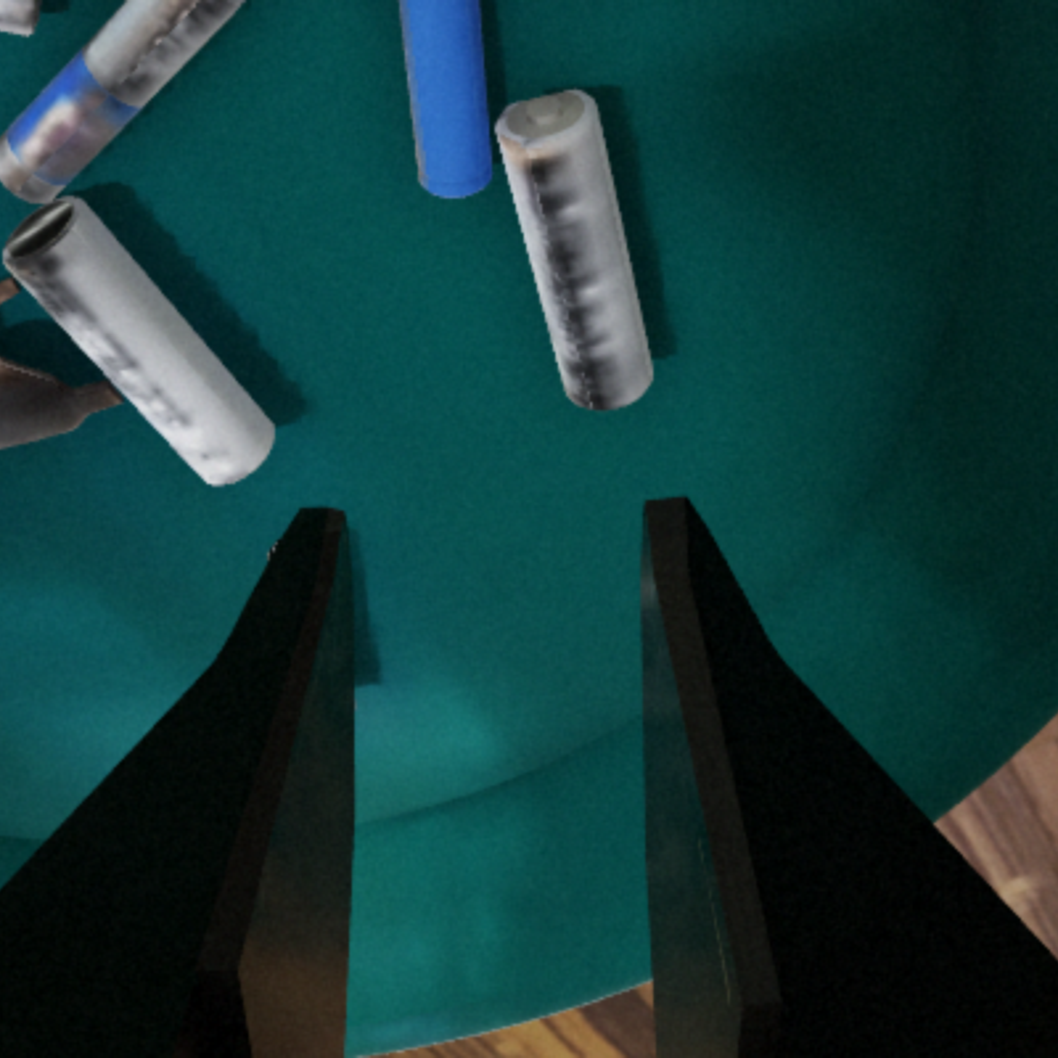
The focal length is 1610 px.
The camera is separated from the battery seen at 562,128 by 21 cm.
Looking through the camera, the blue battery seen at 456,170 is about 22 cm away.
